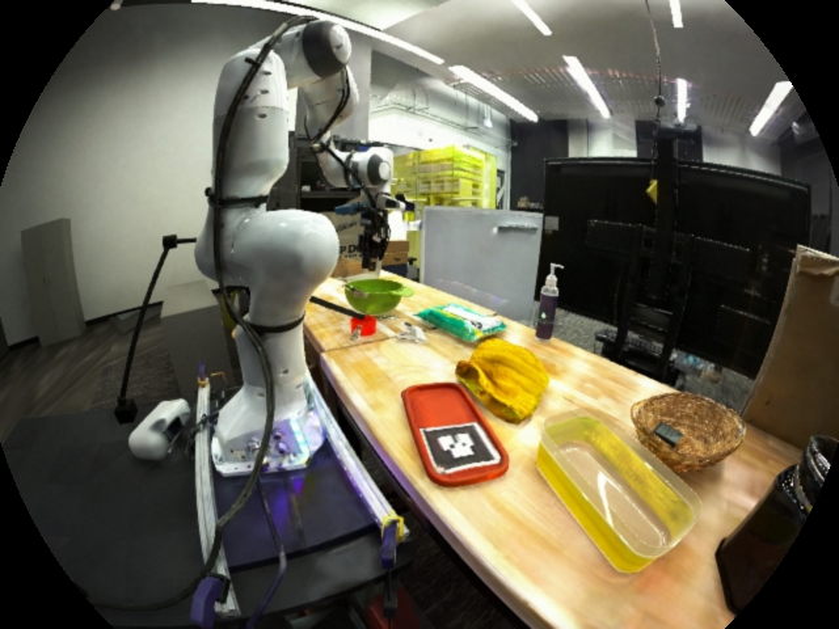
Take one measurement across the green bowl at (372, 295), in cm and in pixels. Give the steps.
True size ≈ 19.1 cm
Edges: (346, 297), (408, 297)
Apparent size = 408 - 346 = 62 px
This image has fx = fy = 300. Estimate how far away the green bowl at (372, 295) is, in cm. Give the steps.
Depth = focal length * true size / apparent size = 300 * 19.1 / 62 = 92.4 cm
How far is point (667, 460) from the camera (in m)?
0.27
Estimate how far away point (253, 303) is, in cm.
35.4
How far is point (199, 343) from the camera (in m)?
1.72
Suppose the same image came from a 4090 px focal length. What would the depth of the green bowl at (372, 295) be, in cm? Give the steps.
Depth = focal length * true size / apparent size = 4090 * 19.1 / 62 = 1260.0 cm
